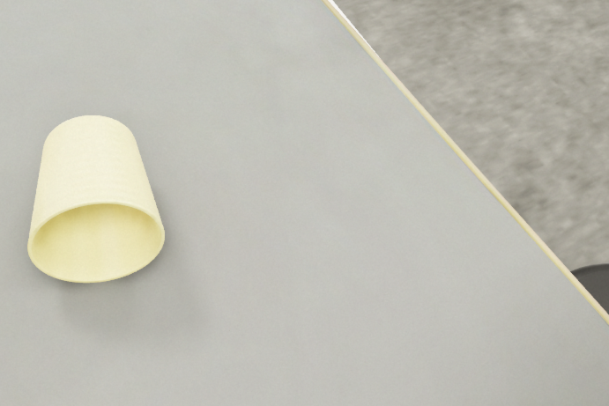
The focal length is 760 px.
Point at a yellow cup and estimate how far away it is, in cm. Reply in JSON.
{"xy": [112, 217], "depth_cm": 49.2}
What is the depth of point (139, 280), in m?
0.473
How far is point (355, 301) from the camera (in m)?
0.493
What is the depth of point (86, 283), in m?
0.465
